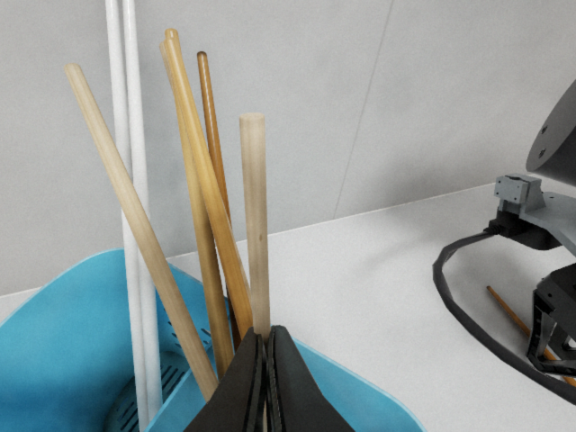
which one closer to camera, the pale chopstick at pixel x=98, y=132 or the white chopstick at pixel x=130, y=11? The pale chopstick.
Let me know the depth of the plain thin chopstick at pixel x=254, y=121. 55 mm.
Which is the more faraway one, the brown chopstick at pixel x=517, y=319 or pixel x=81, y=22? The brown chopstick at pixel x=517, y=319.
Pick the farther one: pixel x=126, y=201 or pixel x=22, y=299. Pixel x=22, y=299.
Range to pixel x=349, y=231? 341 mm.
